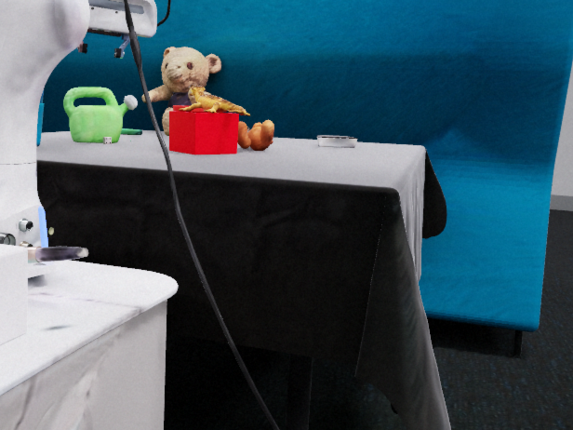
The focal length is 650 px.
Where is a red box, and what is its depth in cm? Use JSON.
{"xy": [212, 139], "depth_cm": 125.3}
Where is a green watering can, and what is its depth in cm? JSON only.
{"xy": [100, 124], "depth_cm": 143.7}
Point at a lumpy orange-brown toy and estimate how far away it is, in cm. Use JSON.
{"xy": [258, 136], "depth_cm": 137.6}
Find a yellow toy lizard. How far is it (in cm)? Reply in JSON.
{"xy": [211, 100], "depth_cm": 128.4}
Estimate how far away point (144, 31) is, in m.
1.249
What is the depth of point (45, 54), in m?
0.806
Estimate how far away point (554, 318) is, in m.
2.115
